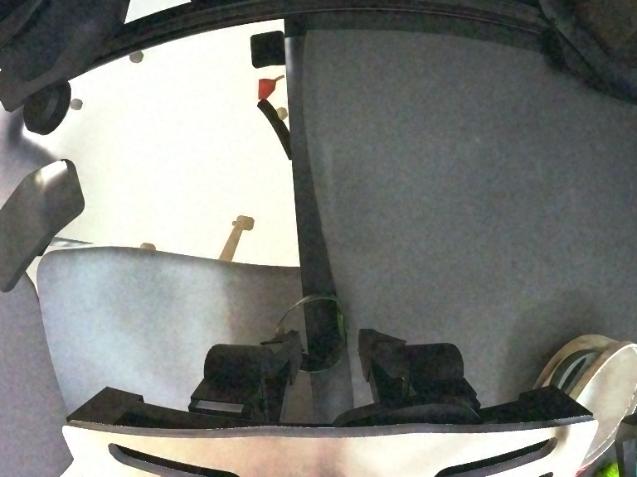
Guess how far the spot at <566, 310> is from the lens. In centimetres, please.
Around 18.4cm.
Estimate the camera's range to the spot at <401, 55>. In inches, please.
Close to 7.0in.
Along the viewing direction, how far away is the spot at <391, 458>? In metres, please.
Its depth is about 0.048m.
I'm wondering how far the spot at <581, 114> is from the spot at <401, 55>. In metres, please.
Just about 0.169m.
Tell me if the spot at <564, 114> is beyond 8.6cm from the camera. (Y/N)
Y.
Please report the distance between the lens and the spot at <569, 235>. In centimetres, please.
Estimated at 18.2cm.
